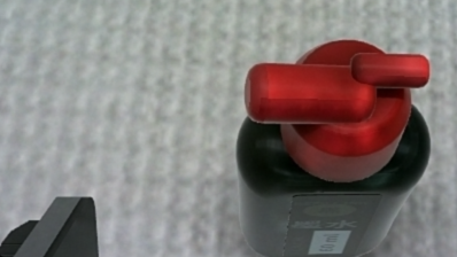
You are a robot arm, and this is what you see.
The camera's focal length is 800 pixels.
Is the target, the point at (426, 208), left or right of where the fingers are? right
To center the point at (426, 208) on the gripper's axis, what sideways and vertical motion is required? right: 0.044 meters, then down: 0.036 meters
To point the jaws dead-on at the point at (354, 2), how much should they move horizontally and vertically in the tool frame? right: 0.023 meters, then up: 0.026 meters
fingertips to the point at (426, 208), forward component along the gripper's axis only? 0.094 meters
